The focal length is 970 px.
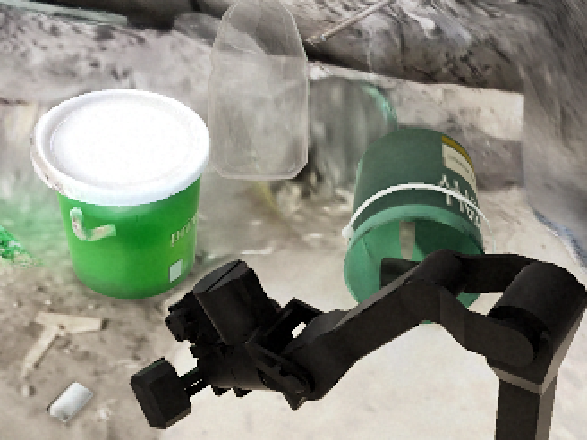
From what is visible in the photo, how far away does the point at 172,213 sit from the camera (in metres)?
1.216

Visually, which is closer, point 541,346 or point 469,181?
point 541,346

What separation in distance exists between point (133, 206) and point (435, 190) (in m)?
0.366

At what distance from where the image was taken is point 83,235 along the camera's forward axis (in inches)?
45.34

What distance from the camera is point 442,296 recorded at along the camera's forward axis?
0.715 meters

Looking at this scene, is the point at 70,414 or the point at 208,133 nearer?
the point at 70,414

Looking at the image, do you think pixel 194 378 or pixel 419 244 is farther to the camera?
pixel 419 244

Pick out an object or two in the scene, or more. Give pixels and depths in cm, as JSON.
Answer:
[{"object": "dark green pail", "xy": [391, 177], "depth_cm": 120.6}]

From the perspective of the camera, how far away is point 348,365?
0.842 metres

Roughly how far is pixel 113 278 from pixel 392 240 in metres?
0.382

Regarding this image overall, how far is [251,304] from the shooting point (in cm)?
89.7

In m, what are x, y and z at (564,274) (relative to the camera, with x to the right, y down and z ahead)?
(0.200, 0.040, 0.701)

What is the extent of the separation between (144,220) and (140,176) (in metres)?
0.060

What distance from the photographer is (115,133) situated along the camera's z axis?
48.47 inches

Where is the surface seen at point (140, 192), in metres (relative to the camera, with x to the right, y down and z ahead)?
(-0.177, -0.032, 1.142)

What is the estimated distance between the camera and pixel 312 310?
91.8 centimetres

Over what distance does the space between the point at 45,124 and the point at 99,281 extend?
0.699ft

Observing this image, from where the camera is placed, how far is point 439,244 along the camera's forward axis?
1333 millimetres
